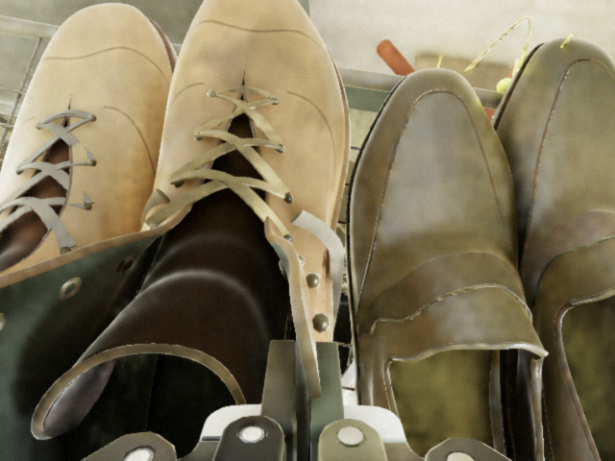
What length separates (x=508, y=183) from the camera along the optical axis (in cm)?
28.0

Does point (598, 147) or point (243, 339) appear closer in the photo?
point (243, 339)

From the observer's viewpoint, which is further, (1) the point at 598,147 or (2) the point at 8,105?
(2) the point at 8,105

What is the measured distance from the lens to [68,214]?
210 millimetres

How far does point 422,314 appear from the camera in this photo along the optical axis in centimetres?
22.7

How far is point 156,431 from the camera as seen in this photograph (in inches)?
8.46

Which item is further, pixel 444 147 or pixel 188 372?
pixel 444 147

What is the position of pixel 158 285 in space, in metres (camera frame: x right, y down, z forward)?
(-0.047, 0.017, 0.143)

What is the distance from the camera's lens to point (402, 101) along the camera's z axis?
0.29 meters

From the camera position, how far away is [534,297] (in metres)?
0.25

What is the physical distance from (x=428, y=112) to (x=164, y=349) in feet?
0.73

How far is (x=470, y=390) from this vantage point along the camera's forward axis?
10.70 inches

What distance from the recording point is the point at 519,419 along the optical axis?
24.2 centimetres

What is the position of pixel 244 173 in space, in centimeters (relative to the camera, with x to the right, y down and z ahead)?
(-2.6, -2.4, 19.2)

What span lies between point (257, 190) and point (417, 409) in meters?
0.17

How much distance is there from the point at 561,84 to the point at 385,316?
0.610 feet

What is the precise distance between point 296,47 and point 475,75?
551 millimetres

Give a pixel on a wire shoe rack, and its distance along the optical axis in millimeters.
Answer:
(37,29), 361 millimeters
